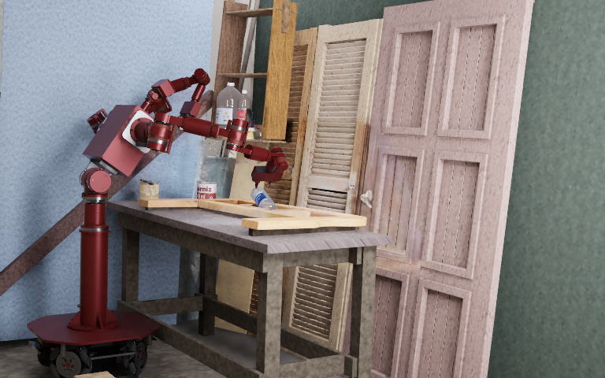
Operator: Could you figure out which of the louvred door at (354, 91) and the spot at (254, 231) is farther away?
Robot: the louvred door at (354, 91)
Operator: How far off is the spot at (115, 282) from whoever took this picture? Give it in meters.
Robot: 4.63 metres
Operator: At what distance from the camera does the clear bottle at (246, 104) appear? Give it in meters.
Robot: 4.65 metres
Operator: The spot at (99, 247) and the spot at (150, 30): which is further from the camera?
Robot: the spot at (150, 30)
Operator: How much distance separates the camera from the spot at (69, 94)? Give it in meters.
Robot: 4.37 metres
